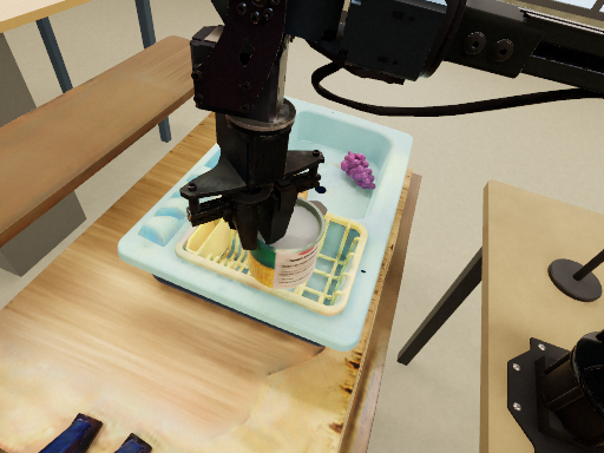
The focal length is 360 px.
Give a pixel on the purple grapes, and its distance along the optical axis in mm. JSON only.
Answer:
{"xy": [360, 165], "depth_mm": 545}

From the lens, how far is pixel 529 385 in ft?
1.424

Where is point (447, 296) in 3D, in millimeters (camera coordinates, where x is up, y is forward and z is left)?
(-177, 913, -367)

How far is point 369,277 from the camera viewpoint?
37.9cm

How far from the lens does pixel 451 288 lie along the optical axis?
90.8 centimetres

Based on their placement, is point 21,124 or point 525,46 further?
point 21,124

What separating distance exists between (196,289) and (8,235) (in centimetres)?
19.1

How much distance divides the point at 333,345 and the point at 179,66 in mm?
523

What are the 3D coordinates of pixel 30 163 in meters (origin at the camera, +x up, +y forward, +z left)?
(0.072, 0.411, 0.308)

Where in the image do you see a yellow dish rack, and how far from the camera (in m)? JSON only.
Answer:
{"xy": [212, 237], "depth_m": 0.384}

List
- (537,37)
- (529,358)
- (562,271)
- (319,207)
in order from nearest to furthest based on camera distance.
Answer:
(537,37), (319,207), (529,358), (562,271)

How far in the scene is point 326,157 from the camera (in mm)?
608

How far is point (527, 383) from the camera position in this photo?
0.435 m

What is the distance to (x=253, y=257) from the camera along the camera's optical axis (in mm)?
296

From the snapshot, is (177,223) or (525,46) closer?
(525,46)

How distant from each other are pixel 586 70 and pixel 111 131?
486 millimetres

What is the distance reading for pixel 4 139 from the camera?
1.417 ft

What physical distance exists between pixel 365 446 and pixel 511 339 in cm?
25.4

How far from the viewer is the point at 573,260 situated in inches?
23.29
